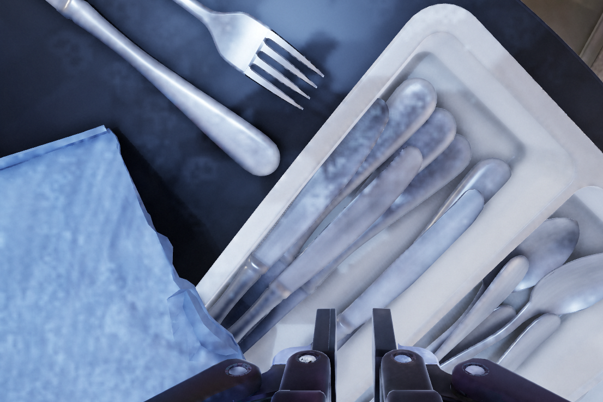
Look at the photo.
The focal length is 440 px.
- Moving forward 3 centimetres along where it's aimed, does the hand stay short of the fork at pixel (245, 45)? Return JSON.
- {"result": true}
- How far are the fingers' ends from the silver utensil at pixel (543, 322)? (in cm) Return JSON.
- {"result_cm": 14.4}
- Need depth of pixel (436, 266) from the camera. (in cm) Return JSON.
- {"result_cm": 23.7}
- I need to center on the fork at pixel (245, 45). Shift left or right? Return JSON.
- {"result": "left"}
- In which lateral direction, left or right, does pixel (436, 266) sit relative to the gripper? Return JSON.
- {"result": "right"}
